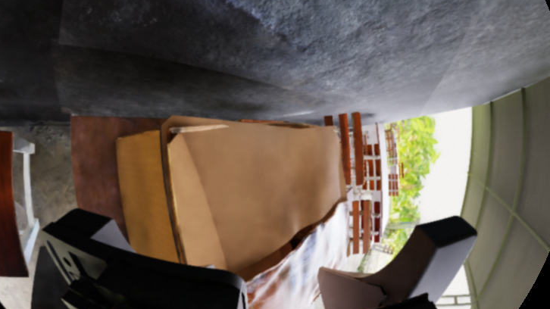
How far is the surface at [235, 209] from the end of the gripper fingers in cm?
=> Approx. 8.2 cm
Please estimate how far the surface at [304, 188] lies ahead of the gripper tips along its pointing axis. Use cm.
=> Approx. 18.3 cm
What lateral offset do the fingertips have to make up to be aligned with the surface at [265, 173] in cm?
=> 0.5 cm to the left
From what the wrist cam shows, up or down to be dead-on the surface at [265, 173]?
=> Up
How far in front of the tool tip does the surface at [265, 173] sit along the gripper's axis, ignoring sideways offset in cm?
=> Approx. 12.5 cm
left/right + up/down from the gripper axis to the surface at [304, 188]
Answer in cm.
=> 5.3 cm to the right and 2.5 cm down
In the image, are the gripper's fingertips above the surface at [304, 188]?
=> No
